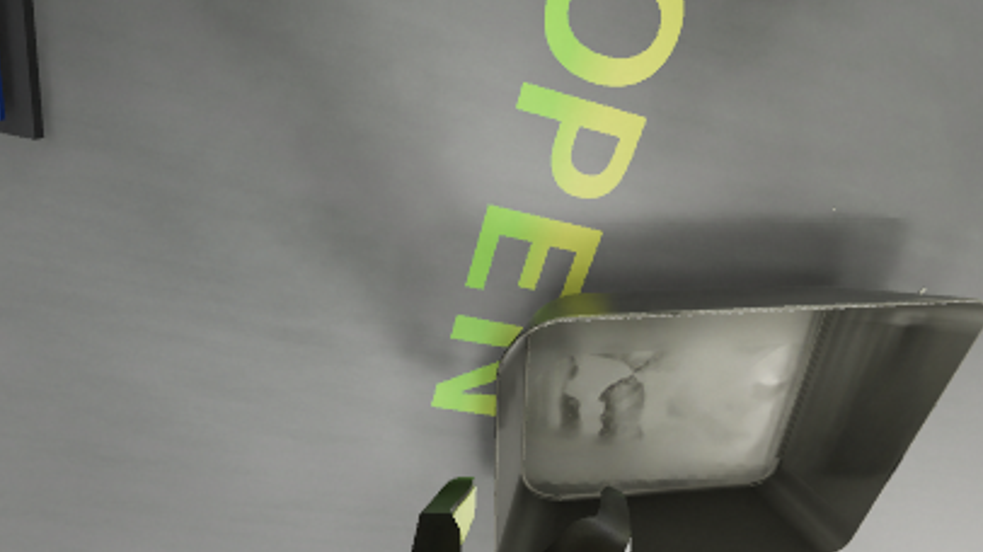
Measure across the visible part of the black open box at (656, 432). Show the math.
True span ~ 14.9 cm
Endpoints: (494, 438), (924, 424)
Span in the image = sqrt((924 - 494)**2 + (438 - 424)**2) = 430 px
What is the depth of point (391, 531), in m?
0.201
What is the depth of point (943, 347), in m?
0.153
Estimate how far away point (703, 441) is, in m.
0.195
